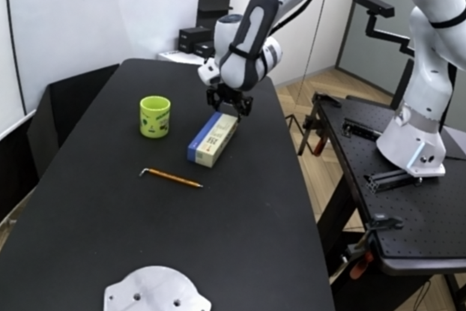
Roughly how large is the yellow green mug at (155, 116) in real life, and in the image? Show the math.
Real size ≈ 12.5 cm
Endpoints: (155, 96), (155, 137)
Size in pixels = 137 - 96 = 41 px
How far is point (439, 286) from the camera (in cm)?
137.2
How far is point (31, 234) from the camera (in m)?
0.60
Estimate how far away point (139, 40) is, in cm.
167.5
